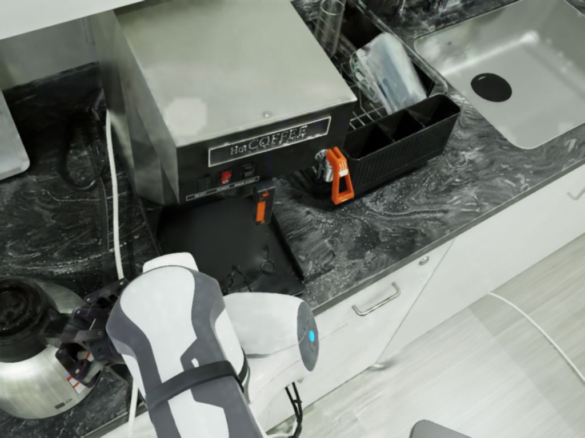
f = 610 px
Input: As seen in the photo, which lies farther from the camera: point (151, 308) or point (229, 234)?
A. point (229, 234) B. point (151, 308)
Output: A.
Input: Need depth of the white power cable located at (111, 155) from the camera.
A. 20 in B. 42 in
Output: B.
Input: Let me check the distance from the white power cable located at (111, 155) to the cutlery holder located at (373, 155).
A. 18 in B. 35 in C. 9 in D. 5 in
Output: A.
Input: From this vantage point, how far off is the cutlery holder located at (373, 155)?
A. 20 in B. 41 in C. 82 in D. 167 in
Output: B.
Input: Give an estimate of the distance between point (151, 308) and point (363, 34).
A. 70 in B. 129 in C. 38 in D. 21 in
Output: C.
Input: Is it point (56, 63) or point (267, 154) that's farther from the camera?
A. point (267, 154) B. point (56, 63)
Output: B.
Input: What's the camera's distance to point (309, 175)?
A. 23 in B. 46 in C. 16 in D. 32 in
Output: B.
